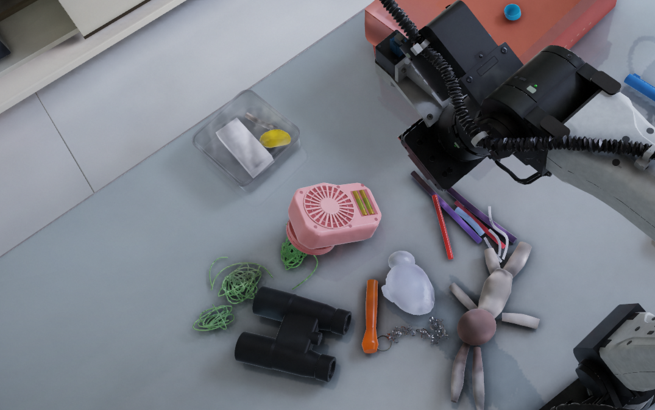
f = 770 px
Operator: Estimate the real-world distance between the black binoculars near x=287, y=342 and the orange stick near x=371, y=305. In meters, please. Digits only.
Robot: 0.114
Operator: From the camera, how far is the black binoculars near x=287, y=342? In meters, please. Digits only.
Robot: 0.938
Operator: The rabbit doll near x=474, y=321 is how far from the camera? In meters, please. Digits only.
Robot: 0.907
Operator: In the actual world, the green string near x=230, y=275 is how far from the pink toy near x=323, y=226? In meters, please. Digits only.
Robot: 0.154
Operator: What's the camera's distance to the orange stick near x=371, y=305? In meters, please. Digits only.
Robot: 0.961
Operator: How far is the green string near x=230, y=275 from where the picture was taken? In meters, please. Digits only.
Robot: 1.015
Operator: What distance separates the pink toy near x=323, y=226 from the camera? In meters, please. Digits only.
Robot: 0.951
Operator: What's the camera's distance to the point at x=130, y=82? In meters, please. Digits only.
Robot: 1.746
